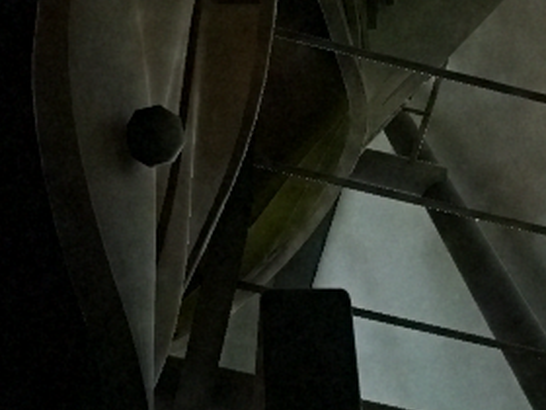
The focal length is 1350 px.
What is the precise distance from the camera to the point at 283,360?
0.104 metres

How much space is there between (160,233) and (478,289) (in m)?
0.244

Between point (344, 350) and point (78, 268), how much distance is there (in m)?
0.022

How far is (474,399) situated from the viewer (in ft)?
1.497

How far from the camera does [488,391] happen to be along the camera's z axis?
1.461ft

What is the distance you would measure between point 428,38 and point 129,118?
30.4 centimetres

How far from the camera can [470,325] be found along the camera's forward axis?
477 mm

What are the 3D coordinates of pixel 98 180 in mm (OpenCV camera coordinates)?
(-13, -2, 99)

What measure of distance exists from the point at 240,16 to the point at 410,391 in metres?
0.338

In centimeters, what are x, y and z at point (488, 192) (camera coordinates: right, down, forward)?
(7.8, -0.5, 49.2)

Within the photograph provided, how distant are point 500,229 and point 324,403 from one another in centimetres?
37.6

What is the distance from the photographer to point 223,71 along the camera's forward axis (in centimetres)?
21.2

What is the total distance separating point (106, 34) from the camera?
10.6cm

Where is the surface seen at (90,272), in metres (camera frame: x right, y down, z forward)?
(-0.013, 0.005, 0.097)

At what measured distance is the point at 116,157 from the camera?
104 millimetres

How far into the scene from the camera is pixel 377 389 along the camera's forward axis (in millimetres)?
576

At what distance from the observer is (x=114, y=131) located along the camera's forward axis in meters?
0.104
